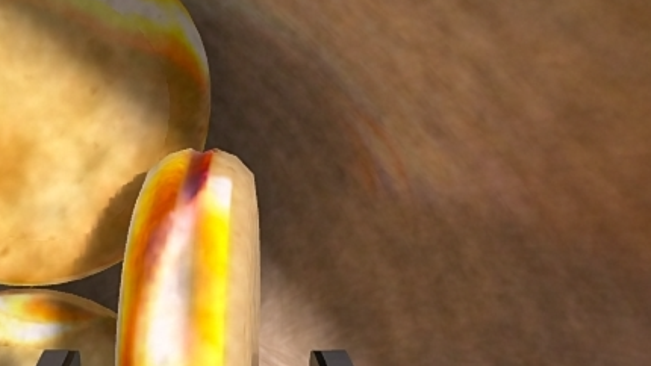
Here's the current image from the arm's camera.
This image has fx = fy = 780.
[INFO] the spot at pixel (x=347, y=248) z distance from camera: 241 millimetres
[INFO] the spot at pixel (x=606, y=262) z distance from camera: 179 millimetres
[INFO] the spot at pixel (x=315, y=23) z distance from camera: 202 millimetres
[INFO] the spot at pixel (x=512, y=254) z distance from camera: 203 millimetres
